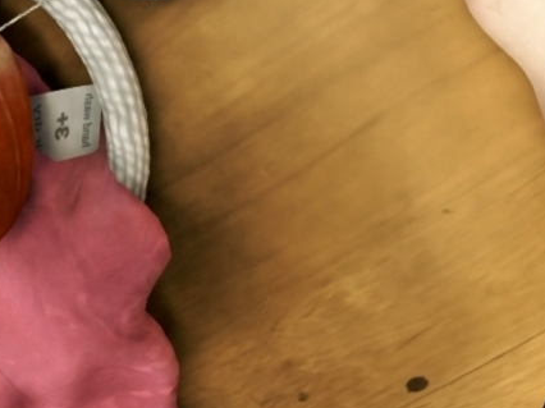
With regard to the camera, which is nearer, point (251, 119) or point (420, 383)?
point (251, 119)

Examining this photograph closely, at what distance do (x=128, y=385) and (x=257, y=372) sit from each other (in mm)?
52

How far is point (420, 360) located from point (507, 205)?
7.5 centimetres

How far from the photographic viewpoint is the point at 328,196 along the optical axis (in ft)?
0.645

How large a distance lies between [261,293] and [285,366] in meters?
0.038

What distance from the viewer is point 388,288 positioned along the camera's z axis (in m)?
0.215

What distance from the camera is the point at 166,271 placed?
0.689 feet

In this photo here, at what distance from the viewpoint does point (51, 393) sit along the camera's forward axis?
191 millimetres

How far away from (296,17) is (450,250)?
0.100m

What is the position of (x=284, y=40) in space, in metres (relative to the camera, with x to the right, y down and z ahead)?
(0.004, -0.049, 0.172)

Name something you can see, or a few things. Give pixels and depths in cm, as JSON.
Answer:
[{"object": "white rope", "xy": [73, 8], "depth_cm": 15.2}]

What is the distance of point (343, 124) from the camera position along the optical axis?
0.607 ft

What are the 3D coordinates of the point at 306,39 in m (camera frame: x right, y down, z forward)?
(0.010, -0.049, 0.172)

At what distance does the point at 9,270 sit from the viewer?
6.64 inches

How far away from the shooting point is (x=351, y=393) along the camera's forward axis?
241 millimetres

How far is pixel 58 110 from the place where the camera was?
0.164 m
